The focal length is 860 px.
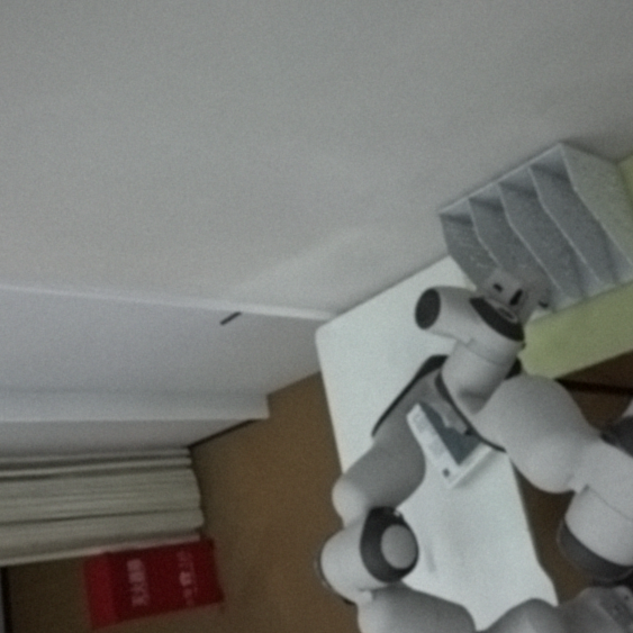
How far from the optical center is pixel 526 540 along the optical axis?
6.461 ft

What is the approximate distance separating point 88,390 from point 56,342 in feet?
2.09

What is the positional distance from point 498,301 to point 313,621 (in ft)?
8.15

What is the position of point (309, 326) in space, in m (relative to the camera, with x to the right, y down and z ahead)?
(-0.022, 0.035, 2.937)

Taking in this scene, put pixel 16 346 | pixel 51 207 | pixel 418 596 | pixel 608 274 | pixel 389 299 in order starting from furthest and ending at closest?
1. pixel 16 346
2. pixel 389 299
3. pixel 608 274
4. pixel 51 207
5. pixel 418 596

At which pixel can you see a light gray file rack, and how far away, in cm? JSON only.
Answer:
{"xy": [596, 223], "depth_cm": 186.7}

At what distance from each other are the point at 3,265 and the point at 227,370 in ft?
5.09

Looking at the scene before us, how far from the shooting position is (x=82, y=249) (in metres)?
1.81

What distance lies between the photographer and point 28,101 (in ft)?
4.21

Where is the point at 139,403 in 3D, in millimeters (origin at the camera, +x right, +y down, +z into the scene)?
(-693, 341, 3398)

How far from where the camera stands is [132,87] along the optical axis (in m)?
1.29

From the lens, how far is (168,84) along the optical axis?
1305mm

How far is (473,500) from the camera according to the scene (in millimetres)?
2089

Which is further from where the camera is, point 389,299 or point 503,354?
point 389,299

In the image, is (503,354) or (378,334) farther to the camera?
(378,334)

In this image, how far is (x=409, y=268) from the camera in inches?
89.40

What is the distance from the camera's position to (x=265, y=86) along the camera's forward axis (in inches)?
53.27

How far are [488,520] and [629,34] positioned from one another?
1.16 meters
